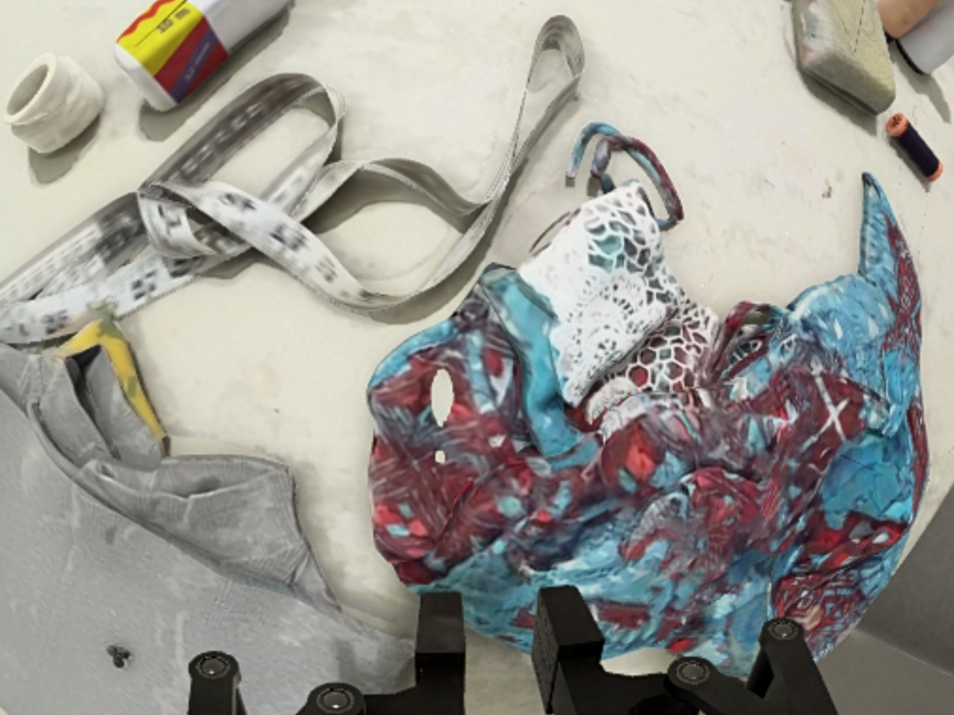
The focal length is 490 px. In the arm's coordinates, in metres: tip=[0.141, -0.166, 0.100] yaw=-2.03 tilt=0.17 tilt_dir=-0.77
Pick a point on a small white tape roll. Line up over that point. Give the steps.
Small white tape roll: at (51, 110)
Where the gripper would land: (450, 486)
Offset right in the image ≈ -0.196 m
Offset up in the image ≈ 0.162 m
Image right, in the arm's axes = (cos(yaw), sin(yaw)) = (cos(-2.03), sin(-2.03)) = (-0.443, -0.896)
Image up, in the arm's axes = (-sin(yaw), cos(yaw)) = (0.896, -0.443)
Move = offset right × image right + offset up × image up = -0.196 × (-0.443, -0.896) + 0.162 × (0.896, -0.443) = (0.232, 0.104) m
New position = tip + move = (0.141, -0.166) + (0.232, 0.104) = (0.373, -0.062) m
Length of the move = √(0.232² + 0.104²) = 0.254 m
Lined up already (within 0.02 m)? 0.254 ≥ 0.02, so no
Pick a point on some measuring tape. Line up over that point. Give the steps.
Measuring tape: at (146, 216)
Where the gripper would land: (450, 486)
Offset right in the image ≈ -0.126 m
Offset up in the image ≈ 0.105 m
Image right, in the arm's axes = (cos(yaw), sin(yaw)) = (cos(-2.03), sin(-2.03)) = (-0.443, -0.896)
Image up, in the arm's axes = (-sin(yaw), cos(yaw)) = (0.896, -0.443)
Move = offset right × image right + offset up × image up = -0.126 × (-0.443, -0.896) + 0.105 × (0.896, -0.443) = (0.150, 0.066) m
New position = tip + move = (0.141, -0.166) + (0.150, 0.066) = (0.291, -0.100) m
Length of the move = √(0.150² + 0.066²) = 0.164 m
Lined up already (within 0.02 m)? 0.164 ≥ 0.02, so no
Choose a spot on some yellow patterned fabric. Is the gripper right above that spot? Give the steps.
Yellow patterned fabric: at (112, 348)
Where the gripper would land: (450, 486)
Offset right in the image ≈ -0.145 m
Offset up in the image ≈ 0.051 m
Image right, in the arm's axes = (cos(yaw), sin(yaw)) = (cos(-2.03), sin(-2.03)) = (-0.443, -0.896)
Image up, in the arm's axes = (-sin(yaw), cos(yaw)) = (0.896, -0.443)
Move = offset right × image right + offset up × image up = -0.145 × (-0.443, -0.896) + 0.051 × (0.896, -0.443) = (0.110, 0.107) m
New position = tip + move = (0.141, -0.166) + (0.110, 0.107) = (0.251, -0.059) m
Length of the move = √(0.110² + 0.107²) = 0.153 m
Lined up (within 0.02 m)? 0.153 ≥ 0.02, so no
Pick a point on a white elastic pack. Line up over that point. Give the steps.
White elastic pack: at (208, 4)
Where the gripper would land: (450, 486)
Offset right in the image ≈ -0.109 m
Offset up in the image ≈ 0.199 m
Image right, in the arm's axes = (cos(yaw), sin(yaw)) = (cos(-2.03), sin(-2.03)) = (-0.443, -0.896)
Image up, in the arm's axes = (-sin(yaw), cos(yaw)) = (0.896, -0.443)
Move = offset right × image right + offset up × image up = -0.109 × (-0.443, -0.896) + 0.199 × (0.896, -0.443) = (0.227, 0.010) m
New position = tip + move = (0.141, -0.166) + (0.227, 0.010) = (0.368, -0.156) m
Length of the move = √(0.227² + 0.010²) = 0.227 m
Lined up already (within 0.02 m)? 0.227 ≥ 0.02, so no
